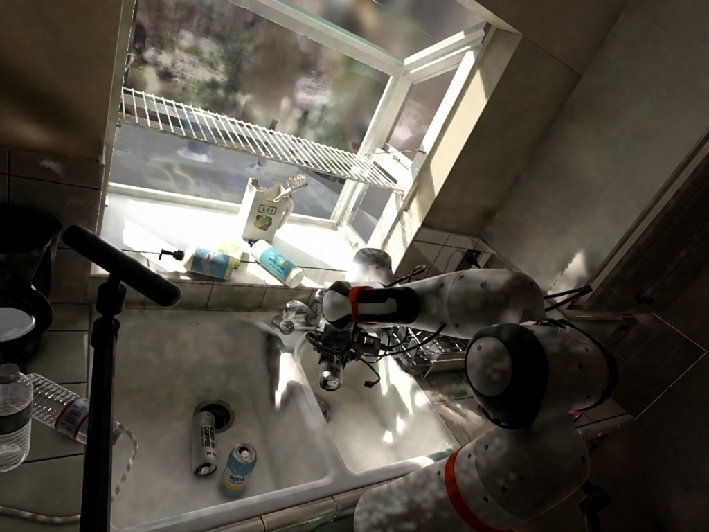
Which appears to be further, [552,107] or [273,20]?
[552,107]

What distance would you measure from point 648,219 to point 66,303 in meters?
1.49

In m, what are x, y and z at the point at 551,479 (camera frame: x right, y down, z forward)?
(0.222, 0.241, 0.461)

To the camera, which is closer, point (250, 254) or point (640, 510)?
point (250, 254)

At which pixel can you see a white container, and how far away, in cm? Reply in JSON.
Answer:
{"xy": [266, 222], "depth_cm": 134.3}

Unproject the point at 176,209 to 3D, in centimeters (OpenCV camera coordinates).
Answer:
(-58.1, -18.4, 133.2)

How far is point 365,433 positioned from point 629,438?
3.634 ft

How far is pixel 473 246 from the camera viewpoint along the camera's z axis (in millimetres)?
1503

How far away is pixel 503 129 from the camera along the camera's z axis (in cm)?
123.1

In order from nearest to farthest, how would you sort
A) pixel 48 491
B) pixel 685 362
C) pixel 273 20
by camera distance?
1. pixel 48 491
2. pixel 273 20
3. pixel 685 362

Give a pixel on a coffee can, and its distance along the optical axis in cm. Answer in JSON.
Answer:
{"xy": [204, 441], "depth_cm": 102.4}

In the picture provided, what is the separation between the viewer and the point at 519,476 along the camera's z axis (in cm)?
47.8

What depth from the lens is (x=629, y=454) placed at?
1.59m

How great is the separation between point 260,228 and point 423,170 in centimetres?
56.6

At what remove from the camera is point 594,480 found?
1686 mm

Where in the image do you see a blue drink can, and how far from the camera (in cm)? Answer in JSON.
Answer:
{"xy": [235, 470], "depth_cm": 94.5}

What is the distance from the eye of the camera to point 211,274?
109.2 cm

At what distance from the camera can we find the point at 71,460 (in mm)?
688

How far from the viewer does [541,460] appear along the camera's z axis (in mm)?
465

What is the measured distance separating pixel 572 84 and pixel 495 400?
1.17m
